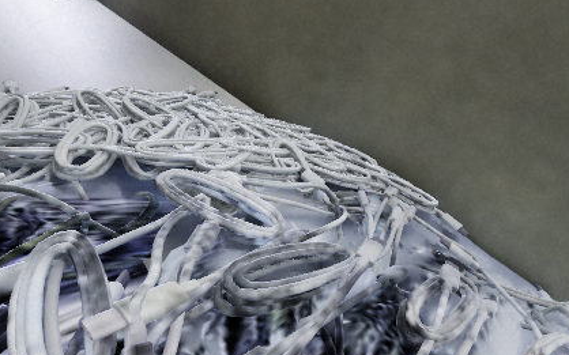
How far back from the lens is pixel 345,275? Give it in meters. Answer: 0.112
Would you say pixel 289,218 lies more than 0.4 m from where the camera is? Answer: No
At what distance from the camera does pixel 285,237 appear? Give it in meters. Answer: 0.147
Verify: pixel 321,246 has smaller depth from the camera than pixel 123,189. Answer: Yes
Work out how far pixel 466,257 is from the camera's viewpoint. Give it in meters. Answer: 0.166
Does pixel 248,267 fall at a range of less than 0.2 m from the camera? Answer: Yes
